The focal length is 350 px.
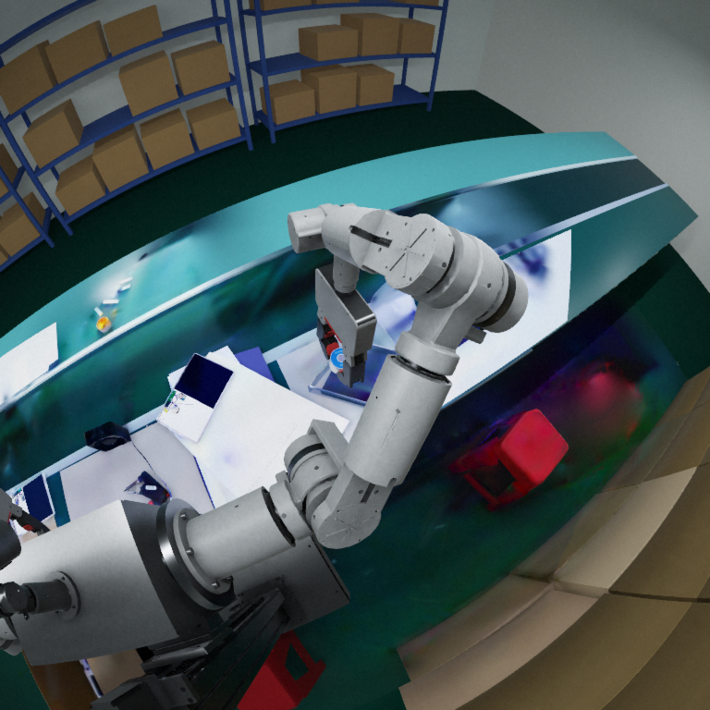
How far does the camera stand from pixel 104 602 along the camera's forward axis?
0.875 feet

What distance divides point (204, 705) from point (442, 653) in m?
1.110

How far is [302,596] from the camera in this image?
1010 mm

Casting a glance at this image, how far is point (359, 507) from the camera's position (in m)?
0.372

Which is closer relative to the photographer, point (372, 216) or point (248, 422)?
point (372, 216)

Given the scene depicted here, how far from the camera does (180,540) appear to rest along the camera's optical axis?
342mm

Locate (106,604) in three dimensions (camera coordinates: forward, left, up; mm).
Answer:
(266, 302, -303)

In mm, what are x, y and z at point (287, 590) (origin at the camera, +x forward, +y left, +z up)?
(1007, 238, -825)

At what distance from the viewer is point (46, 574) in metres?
0.266

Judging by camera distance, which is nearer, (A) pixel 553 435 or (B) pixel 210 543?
(B) pixel 210 543

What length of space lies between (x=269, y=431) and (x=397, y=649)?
1.264 metres

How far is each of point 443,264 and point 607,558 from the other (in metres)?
1.325

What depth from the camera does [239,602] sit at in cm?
98.3

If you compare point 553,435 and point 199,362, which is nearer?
point 199,362

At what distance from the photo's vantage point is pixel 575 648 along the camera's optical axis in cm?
55.9

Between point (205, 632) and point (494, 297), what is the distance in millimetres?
690

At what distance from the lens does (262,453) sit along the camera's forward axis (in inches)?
35.60

